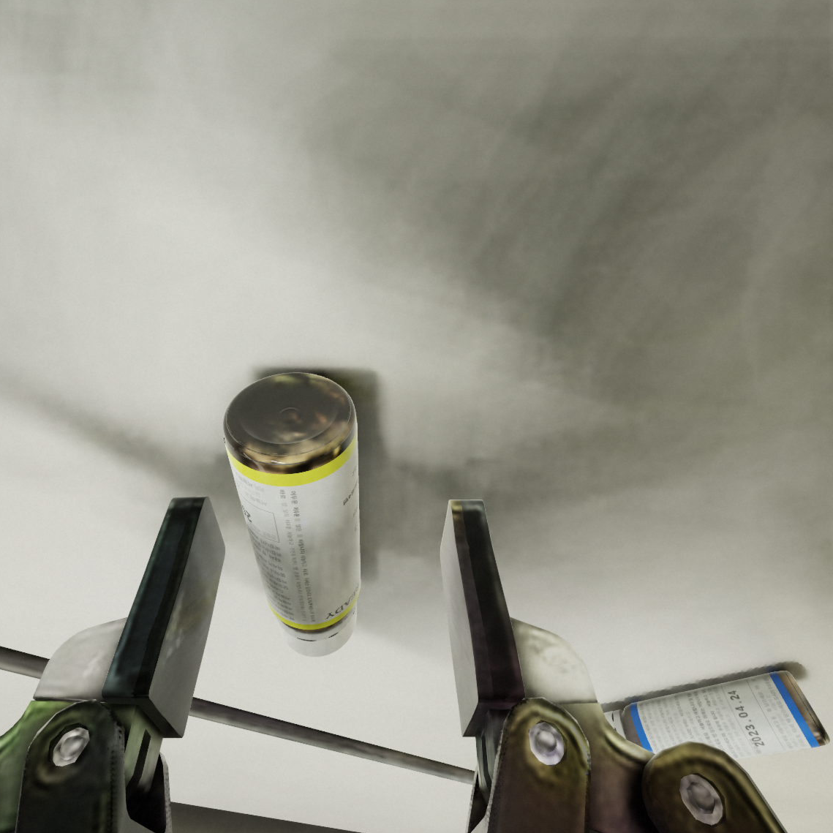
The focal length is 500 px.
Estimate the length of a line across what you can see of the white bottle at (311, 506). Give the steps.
True size ≈ 2.3 cm
Endpoints: (242, 508), (358, 505)
Size in pixels = √((358 − 242)² + (508 − 505)²) = 116 px
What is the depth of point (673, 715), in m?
0.196
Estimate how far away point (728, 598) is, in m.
0.157
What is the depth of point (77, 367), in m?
0.098
